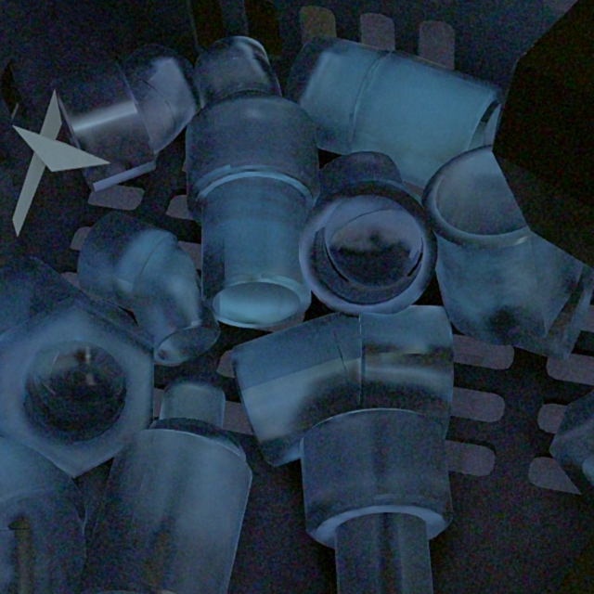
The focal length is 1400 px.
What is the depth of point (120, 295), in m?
0.37
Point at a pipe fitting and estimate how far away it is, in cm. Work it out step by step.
Pixel: (354, 204)
Edges: (301, 268), (424, 207)
Size in the image = √((424 − 301)² + (268 − 207)²) = 137 px
Actual size ≈ 3.3 cm
Depth = focal length × actual size ÷ size in the image = 1400 × 3.3 ÷ 137 = 33.7 cm
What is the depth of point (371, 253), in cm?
36.7
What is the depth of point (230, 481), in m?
0.33
